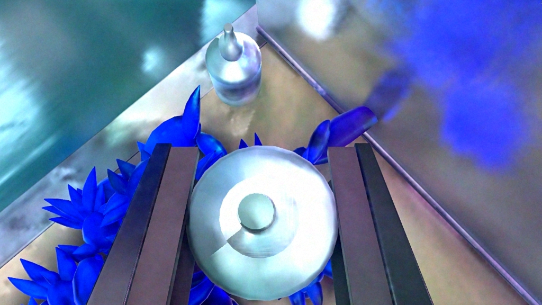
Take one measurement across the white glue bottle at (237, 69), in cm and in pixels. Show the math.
True size ≈ 3.5 cm
Opposite edges: (207, 69), (261, 69)
Size in the image = 261 − 207 = 54 px
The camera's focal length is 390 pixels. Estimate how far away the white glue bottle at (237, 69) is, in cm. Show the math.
Depth = focal length × true size / size in the image = 390 × 3.5 / 54 = 25.3 cm
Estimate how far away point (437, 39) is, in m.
0.159
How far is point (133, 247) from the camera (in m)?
0.082
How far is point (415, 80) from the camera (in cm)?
19.1
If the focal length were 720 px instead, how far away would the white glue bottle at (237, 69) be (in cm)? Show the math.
Depth = focal length × true size / size in the image = 720 × 3.5 / 54 = 46.7 cm
